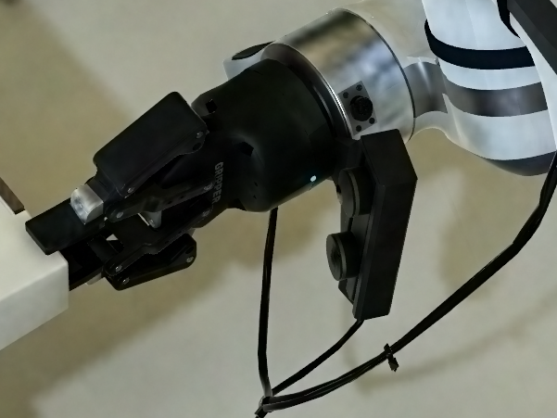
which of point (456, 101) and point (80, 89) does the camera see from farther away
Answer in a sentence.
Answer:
Point (80, 89) lies farther out.
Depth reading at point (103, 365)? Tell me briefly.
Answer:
Roughly 1.62 meters.
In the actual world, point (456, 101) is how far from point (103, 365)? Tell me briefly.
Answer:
About 0.42 meters, straight-line.
